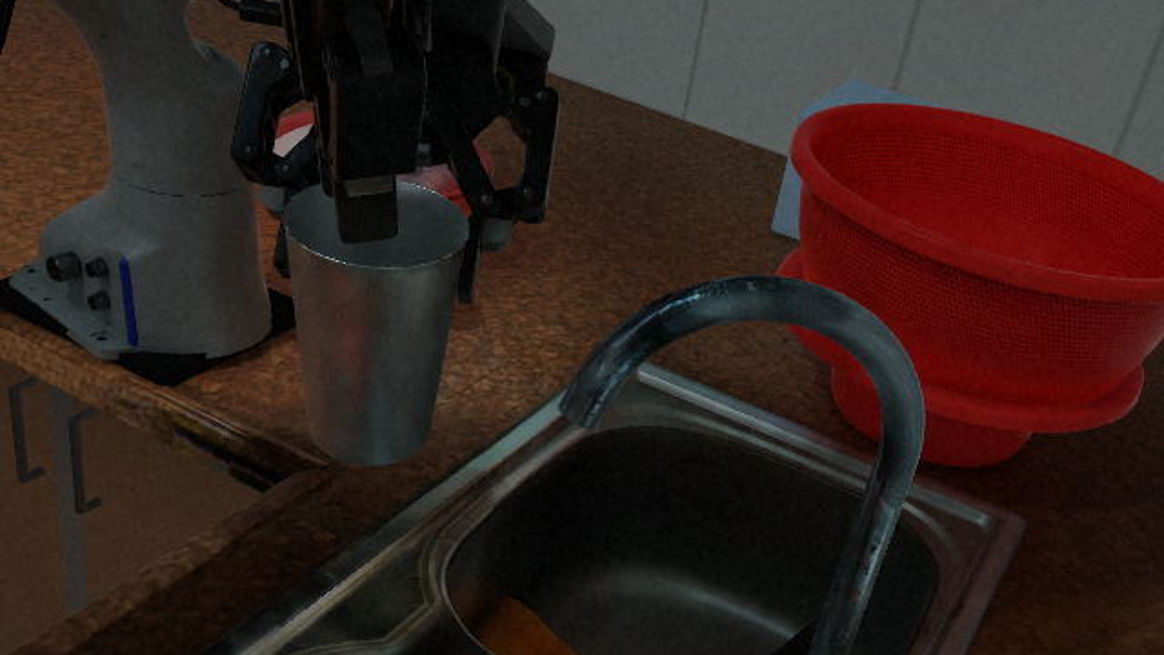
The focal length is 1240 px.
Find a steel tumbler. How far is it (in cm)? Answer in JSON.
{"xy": [386, 304], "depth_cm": 52.8}
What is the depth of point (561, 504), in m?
1.10
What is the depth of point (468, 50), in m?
0.58
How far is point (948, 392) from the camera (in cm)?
102.3
